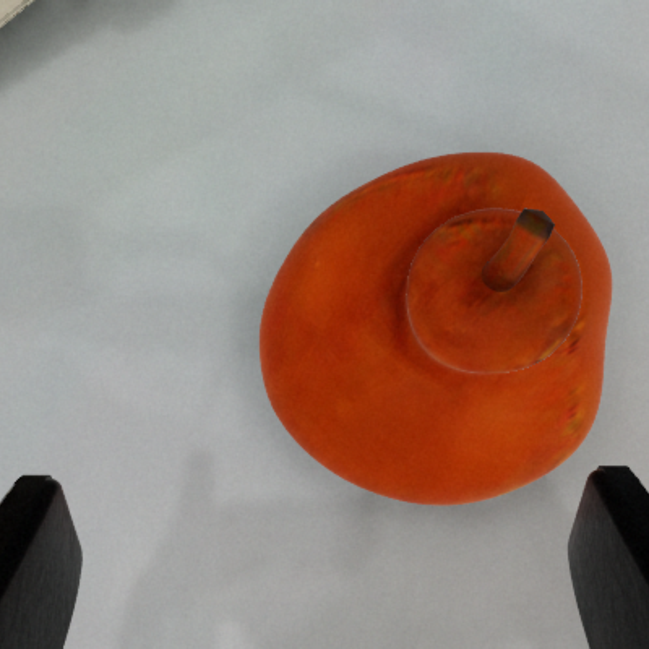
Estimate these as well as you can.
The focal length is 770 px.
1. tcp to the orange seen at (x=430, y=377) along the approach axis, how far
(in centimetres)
4.3 centimetres
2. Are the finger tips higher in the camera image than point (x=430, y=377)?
no
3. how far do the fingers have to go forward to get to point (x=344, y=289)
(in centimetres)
6.3 centimetres
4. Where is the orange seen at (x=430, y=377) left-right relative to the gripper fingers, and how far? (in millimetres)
22 millimetres to the right
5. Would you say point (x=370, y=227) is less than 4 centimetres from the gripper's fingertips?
no
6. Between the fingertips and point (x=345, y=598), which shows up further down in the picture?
point (x=345, y=598)
